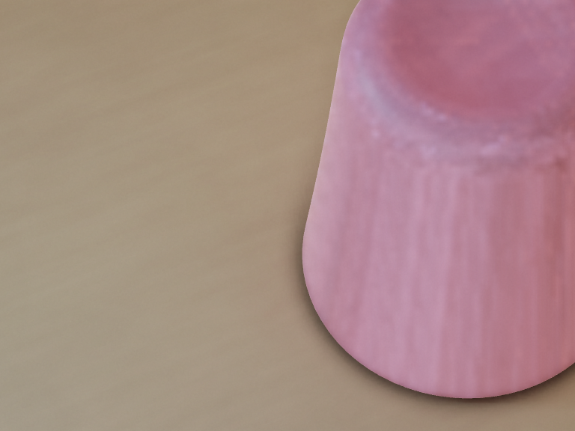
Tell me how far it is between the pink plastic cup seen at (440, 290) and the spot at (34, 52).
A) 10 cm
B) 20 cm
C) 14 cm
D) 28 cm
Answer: C
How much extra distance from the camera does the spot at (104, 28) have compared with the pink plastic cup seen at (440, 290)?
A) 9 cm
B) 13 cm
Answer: A
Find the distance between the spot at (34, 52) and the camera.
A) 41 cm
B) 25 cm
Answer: A
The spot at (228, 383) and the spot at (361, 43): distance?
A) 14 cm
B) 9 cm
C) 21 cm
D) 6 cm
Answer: B
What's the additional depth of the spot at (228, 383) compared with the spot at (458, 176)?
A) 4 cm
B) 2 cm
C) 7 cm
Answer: C
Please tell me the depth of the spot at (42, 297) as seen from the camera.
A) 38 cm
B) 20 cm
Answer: A
